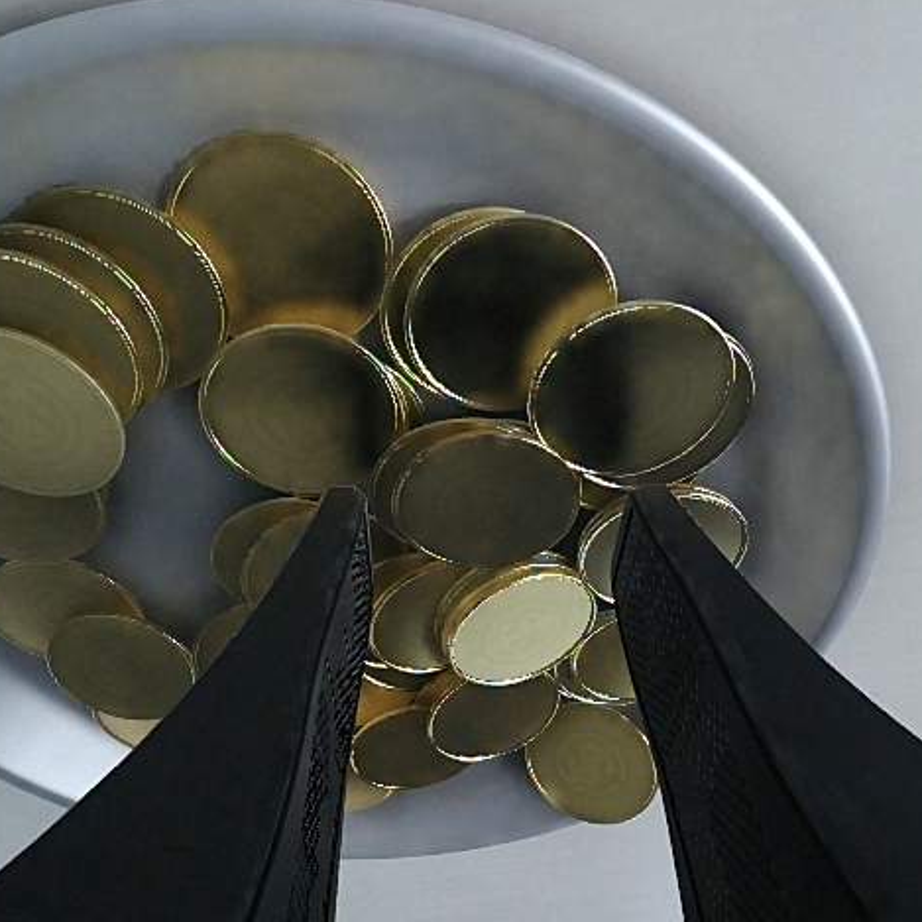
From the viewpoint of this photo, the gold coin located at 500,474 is 11.6 cm away.
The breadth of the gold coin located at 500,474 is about 3.3 cm.
